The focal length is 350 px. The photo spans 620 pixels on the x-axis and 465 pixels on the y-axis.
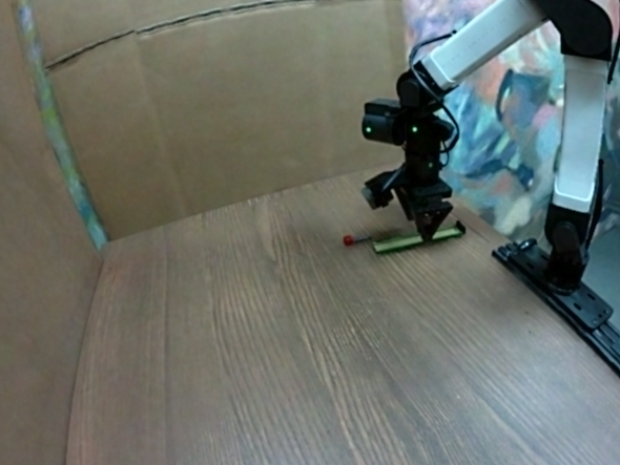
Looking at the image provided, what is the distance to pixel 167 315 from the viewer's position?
0.54m

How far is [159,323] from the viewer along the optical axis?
0.53 m

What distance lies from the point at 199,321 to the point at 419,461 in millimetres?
378

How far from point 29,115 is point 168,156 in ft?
1.06

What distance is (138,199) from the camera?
749 mm

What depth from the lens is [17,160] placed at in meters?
0.42

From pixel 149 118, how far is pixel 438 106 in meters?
0.57

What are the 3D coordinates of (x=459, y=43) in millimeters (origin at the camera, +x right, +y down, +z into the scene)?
(190, -244, 378)

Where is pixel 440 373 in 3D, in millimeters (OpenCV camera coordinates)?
(163, 175, 393)

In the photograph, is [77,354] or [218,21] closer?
[77,354]

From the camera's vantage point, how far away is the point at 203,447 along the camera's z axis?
13.60 inches

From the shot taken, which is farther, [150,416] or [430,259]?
[430,259]

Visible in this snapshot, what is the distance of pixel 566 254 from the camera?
38.8 centimetres

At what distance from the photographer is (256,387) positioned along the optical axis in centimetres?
41.3

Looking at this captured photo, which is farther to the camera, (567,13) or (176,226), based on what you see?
(176,226)

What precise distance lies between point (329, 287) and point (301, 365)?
153 millimetres

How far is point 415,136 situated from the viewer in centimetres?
49.3
